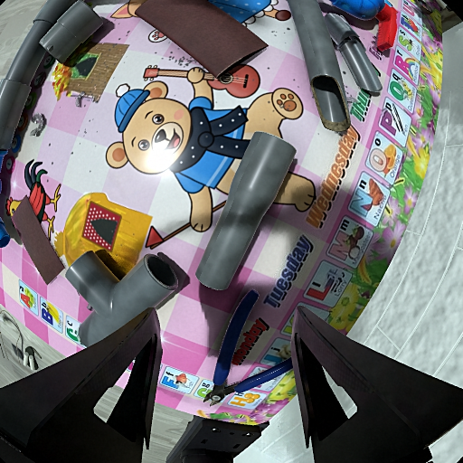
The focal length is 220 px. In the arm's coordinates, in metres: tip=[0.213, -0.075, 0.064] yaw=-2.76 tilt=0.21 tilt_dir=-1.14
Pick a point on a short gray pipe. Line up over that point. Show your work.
Short gray pipe: pixel (250, 193)
Going straight down, the gripper lands at: (225, 289)
Gap right in the image: about 0.014 m
Gap up in the image: about 0.055 m
Image right, in the arm's axes = (cos(yaw), sin(yaw)) = (cos(-2.76), sin(-2.76)) = (-0.928, -0.372)
Image up, in the arm's axes = (-sin(yaw), cos(yaw)) = (0.372, -0.928)
Move = gap right * image right + gap up * image up = 0.014 * (-0.928, -0.372) + 0.055 * (0.372, -0.928) = (0.007, -0.056) m
New position = tip + move = (0.213, -0.075) + (0.007, -0.056) = (0.220, -0.131) m
Distance to move = sqrt(0.007^2 + (-0.056)^2) = 0.056 m
Lined up before moving (within 0.02 m)? 0.056 >= 0.02, so no
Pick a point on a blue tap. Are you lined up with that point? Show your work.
Blue tap: pixel (346, 6)
Going straight down, the gripper lands at: (225, 289)
Gap right in the image: about 0.089 m
Gap up in the image: about 0.198 m
Image right, in the arm's axes = (cos(yaw), sin(yaw)) = (cos(-2.76), sin(-2.76)) = (-0.928, -0.372)
Image up, in the arm's axes = (-sin(yaw), cos(yaw)) = (0.372, -0.928)
Move = gap right * image right + gap up * image up = 0.089 * (-0.928, -0.372) + 0.198 * (0.372, -0.928) = (-0.009, -0.217) m
New position = tip + move = (0.213, -0.075) + (-0.009, -0.217) = (0.204, -0.292) m
Distance to move = sqrt((-0.009)^2 + (-0.217)^2) = 0.217 m
Lined up (within 0.02 m)? 0.217 >= 0.02, so no
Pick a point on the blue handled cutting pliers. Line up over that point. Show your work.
Blue handled cutting pliers: pixel (225, 356)
Going straight down, the gripper lands at: (225, 289)
Gap right in the image: about -0.001 m
Gap up in the image: about -0.061 m
Image right, in the arm's axes = (cos(yaw), sin(yaw)) = (cos(-2.76), sin(-2.76)) = (-0.928, -0.372)
Image up, in the arm's axes = (-sin(yaw), cos(yaw)) = (0.372, -0.928)
Move = gap right * image right + gap up * image up = -0.001 * (-0.928, -0.372) + (-0.061) * (0.372, -0.928) = (-0.022, 0.057) m
New position = tip + move = (0.213, -0.075) + (-0.022, 0.057) = (0.191, -0.018) m
Distance to move = sqrt((-0.022)^2 + 0.057^2) = 0.061 m
Lined up before moving (within 0.02 m)? 0.061 >= 0.02, so no
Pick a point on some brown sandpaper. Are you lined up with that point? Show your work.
Brown sandpaper: pixel (203, 37)
Going straight down, the gripper lands at: (225, 289)
Gap right in the image: about -0.011 m
Gap up in the image: about 0.157 m
Image right, in the arm's axes = (cos(yaw), sin(yaw)) = (cos(-2.76), sin(-2.76)) = (-0.928, -0.372)
Image up, in the arm's axes = (-sin(yaw), cos(yaw)) = (0.372, -0.928)
Move = gap right * image right + gap up * image up = -0.011 * (-0.928, -0.372) + 0.157 * (0.372, -0.928) = (0.069, -0.142) m
New position = tip + move = (0.213, -0.075) + (0.069, -0.142) = (0.282, -0.217) m
Distance to move = sqrt(0.069^2 + (-0.142)^2) = 0.158 m
Lined up (within 0.02 m)? 0.158 >= 0.02, so no
